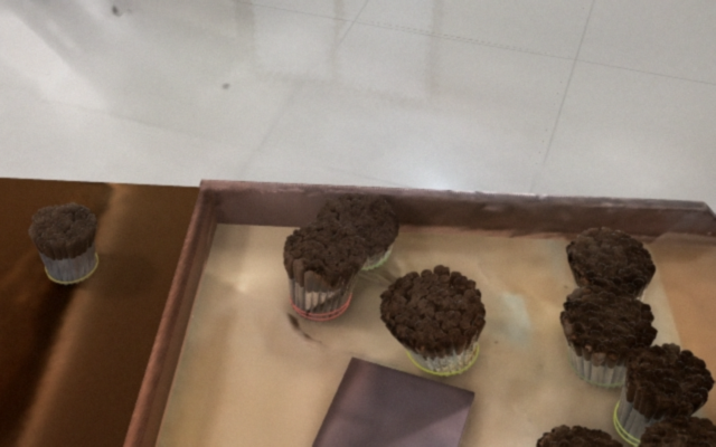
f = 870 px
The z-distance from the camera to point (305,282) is 69.2 centimetres.
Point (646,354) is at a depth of 63.2 centimetres.
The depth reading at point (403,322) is 65.8 centimetres.
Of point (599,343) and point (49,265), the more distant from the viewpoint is point (49,265).
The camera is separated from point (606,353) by 63.5 centimetres.
